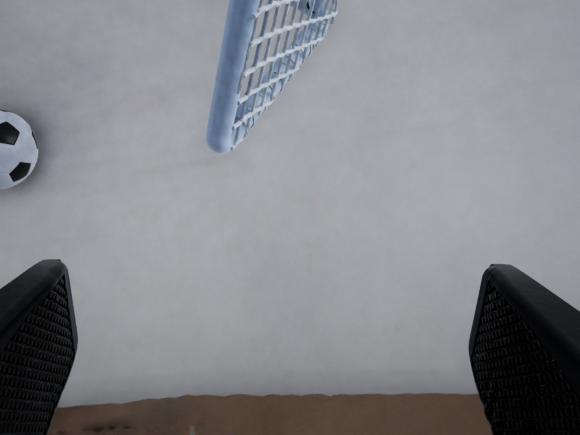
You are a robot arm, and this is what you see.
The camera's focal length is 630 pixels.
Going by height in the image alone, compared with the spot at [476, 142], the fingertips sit lower.
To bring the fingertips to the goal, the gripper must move 2 cm to the left, 1 cm up and 8 cm forward.
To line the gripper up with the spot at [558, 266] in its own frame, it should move 12 cm to the right and 7 cm down.
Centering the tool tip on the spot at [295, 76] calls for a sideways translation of 1 cm to the right.
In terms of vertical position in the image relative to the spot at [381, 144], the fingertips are further down.
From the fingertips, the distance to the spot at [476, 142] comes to 19 cm.
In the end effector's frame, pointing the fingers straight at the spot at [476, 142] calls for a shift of 9 cm to the right and 3 cm down.
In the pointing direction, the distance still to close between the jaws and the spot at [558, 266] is 14 cm.
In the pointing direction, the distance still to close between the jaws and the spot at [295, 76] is 19 cm.
